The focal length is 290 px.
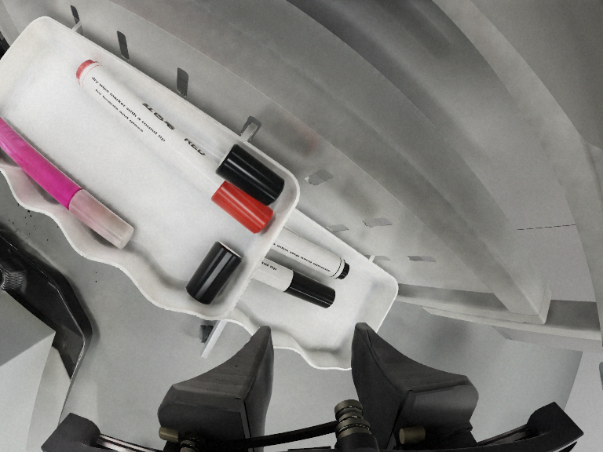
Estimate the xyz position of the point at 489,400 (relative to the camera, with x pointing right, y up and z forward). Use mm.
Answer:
(1185, -1101, 1299)

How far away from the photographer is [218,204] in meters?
0.14

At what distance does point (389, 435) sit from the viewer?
0.210 feet

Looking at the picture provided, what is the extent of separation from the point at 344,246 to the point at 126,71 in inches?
6.75

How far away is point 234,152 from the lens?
0.12 m

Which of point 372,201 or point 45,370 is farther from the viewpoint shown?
point 45,370

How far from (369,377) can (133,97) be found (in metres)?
0.17

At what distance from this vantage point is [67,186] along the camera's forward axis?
0.366 feet

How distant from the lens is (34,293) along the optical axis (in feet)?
1.58

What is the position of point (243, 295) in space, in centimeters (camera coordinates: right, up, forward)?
(-4.2, -4.9, 19.7)

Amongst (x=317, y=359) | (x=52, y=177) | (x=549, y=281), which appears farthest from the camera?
(x=549, y=281)

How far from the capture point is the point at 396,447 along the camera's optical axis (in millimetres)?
60

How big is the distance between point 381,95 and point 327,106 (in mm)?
17

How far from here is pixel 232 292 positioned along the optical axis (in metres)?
0.14

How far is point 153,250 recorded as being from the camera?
0.459ft

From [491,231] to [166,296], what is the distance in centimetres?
14.6

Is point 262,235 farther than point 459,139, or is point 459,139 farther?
point 459,139

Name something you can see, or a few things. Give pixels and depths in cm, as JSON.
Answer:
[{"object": "black cap", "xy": [232, 169], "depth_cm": 12.4}, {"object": "white marker", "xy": [153, 123], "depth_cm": 12.3}]
